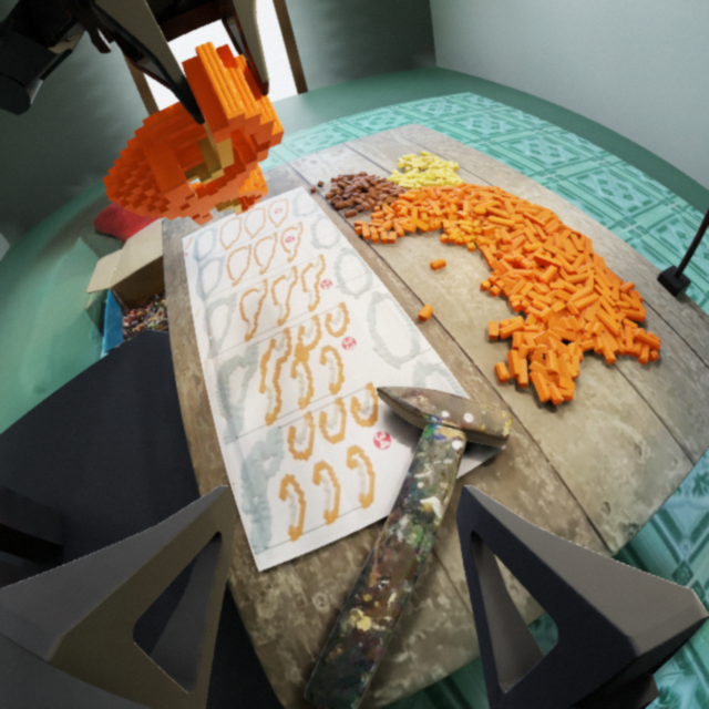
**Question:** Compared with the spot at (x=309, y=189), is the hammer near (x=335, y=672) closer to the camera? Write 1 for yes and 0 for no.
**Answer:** 1

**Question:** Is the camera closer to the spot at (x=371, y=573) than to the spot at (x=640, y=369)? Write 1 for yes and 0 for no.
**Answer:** 1

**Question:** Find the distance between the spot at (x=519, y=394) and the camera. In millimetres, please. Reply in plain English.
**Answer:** Measured from the camera, the spot at (x=519, y=394) is 247 mm away.

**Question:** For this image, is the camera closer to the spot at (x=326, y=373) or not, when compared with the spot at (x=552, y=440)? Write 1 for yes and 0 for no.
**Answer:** 0

